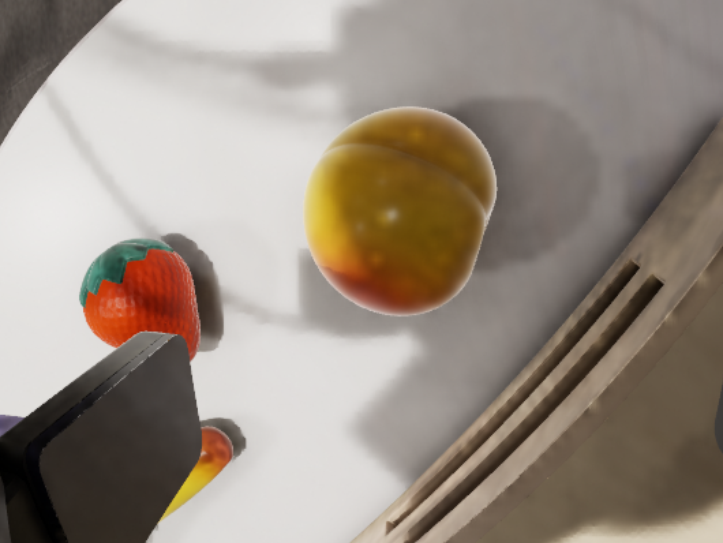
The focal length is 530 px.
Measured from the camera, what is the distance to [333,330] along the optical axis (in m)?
0.203

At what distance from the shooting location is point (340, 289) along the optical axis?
0.482 feet

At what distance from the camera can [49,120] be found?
0.195m

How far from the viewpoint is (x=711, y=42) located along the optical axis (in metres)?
0.155

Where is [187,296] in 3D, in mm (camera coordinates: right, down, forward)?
(-62, 10, 181)

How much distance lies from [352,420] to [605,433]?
104 millimetres

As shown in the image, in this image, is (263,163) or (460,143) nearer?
(460,143)

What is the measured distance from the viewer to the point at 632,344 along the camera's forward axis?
0.139 meters

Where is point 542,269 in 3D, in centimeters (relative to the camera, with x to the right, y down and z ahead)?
(6.6, 0.0, 18.7)

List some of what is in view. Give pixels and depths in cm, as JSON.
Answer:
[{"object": "round fruit", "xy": [404, 197], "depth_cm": 12.6}]

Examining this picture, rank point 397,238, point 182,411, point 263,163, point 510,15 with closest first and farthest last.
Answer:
point 182,411
point 397,238
point 510,15
point 263,163

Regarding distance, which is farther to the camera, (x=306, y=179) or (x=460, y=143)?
(x=306, y=179)

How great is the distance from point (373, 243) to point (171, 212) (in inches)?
4.15

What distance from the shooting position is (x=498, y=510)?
0.155 meters

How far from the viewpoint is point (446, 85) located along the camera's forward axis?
0.174 m

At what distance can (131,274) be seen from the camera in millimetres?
166

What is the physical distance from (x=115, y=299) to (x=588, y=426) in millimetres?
154

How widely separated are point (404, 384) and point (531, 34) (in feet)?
0.459
